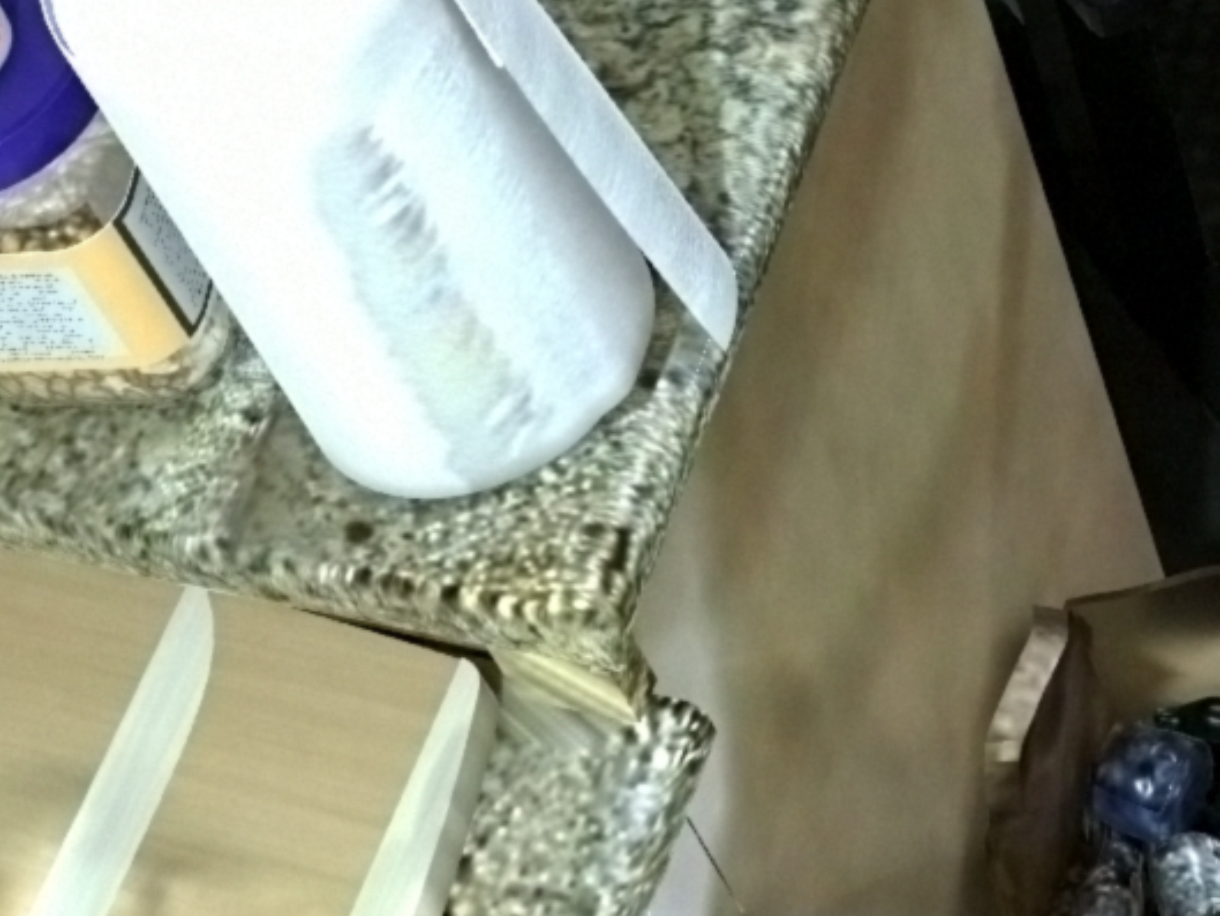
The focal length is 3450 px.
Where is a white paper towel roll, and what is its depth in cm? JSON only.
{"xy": [360, 171], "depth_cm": 121.9}
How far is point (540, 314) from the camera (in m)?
1.328
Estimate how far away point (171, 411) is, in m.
1.462
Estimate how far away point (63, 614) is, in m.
1.534
